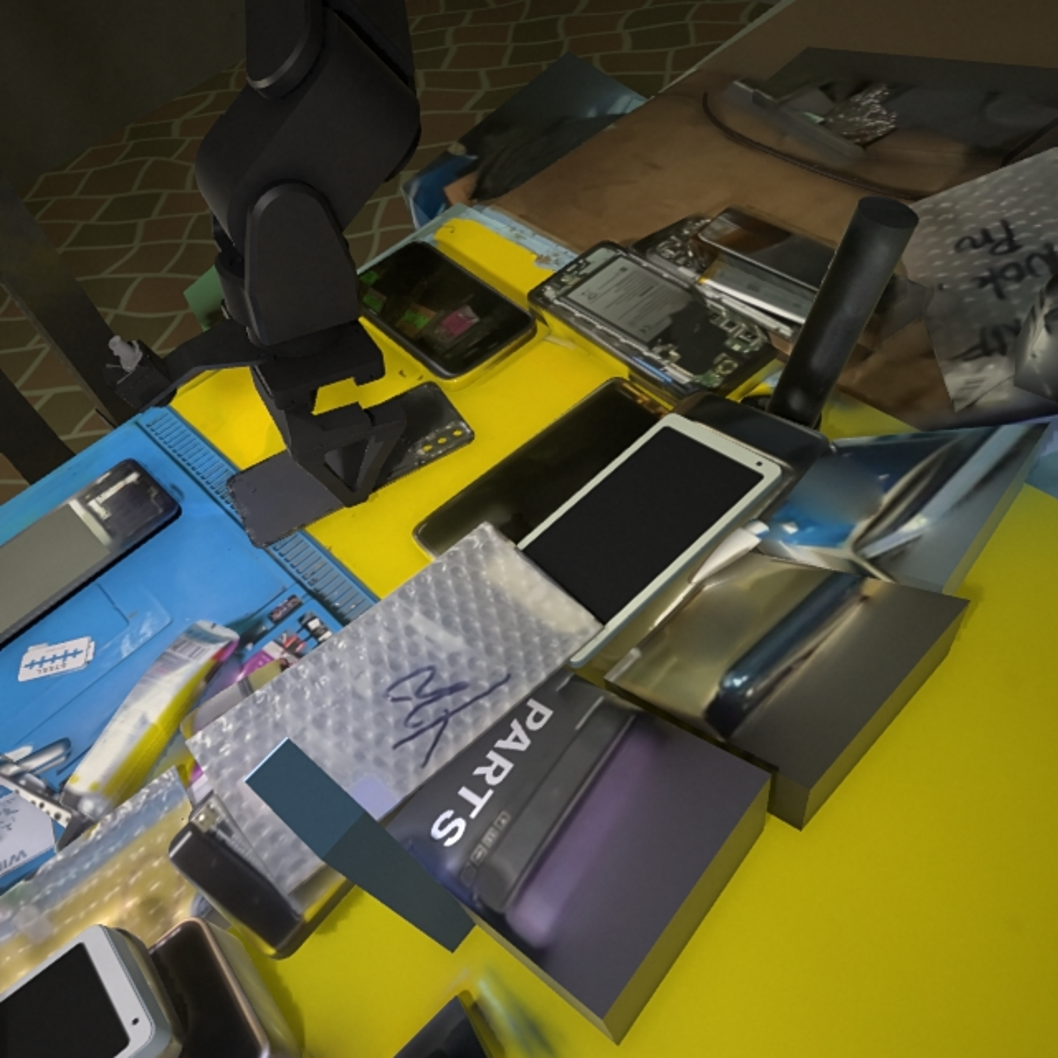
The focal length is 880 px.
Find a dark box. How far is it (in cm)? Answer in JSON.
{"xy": [614, 867], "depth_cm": 33.8}
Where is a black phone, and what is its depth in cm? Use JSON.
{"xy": [400, 293], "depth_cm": 67.3}
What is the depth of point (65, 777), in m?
0.475
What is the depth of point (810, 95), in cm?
75.4
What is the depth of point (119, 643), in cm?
52.4
